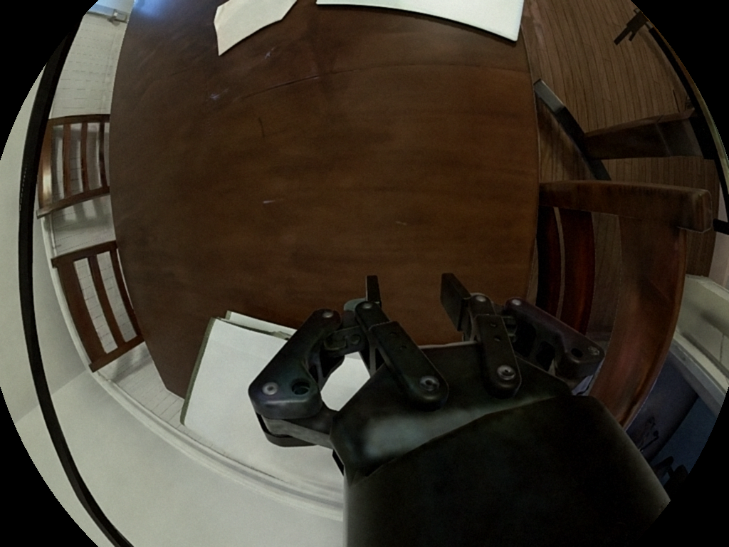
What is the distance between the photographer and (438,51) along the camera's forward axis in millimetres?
251

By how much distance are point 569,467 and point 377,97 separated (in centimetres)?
37.5

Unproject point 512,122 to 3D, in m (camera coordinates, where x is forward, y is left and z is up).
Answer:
(0.262, -0.190, 0.194)

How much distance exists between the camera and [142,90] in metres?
0.359

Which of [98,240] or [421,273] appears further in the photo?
[98,240]

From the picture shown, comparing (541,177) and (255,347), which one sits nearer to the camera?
(255,347)

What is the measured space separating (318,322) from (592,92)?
1.464m

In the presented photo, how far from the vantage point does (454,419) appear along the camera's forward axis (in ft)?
0.203

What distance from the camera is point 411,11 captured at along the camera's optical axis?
0.756 ft

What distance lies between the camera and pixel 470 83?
258mm

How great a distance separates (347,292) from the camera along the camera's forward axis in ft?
1.280

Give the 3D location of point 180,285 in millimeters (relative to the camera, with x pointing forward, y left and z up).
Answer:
(485, 409, -26)

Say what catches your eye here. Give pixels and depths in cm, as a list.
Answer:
- wooden chair [656, 297]: 14.1 cm

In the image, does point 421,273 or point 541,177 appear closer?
point 421,273

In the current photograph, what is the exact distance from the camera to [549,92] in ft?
2.207

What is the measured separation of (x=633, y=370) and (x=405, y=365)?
0.316 metres

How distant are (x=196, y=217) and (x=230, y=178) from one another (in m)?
0.114

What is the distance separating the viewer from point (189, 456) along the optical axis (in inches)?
18.59
